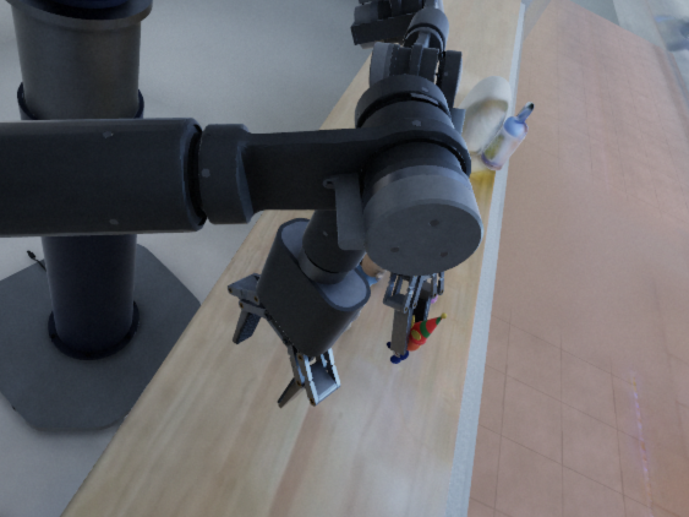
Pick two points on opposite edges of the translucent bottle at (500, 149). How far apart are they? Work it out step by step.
Real span ≈ 9.1 cm
Opposite edges: (487, 167), (510, 136)
Span in the image = √((510 - 487)² + (167 - 136)²) = 39 px
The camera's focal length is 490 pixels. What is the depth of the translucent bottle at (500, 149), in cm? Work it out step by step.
Distance from the camera = focal length × real span / span in the image = 490 × 9.1 / 39 = 114.3 cm
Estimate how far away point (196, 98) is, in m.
2.095
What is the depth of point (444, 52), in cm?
56.2
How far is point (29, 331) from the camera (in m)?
1.242
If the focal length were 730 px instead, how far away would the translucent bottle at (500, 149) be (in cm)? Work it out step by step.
Distance from the camera = focal length × real span / span in the image = 730 × 9.1 / 39 = 170.3 cm
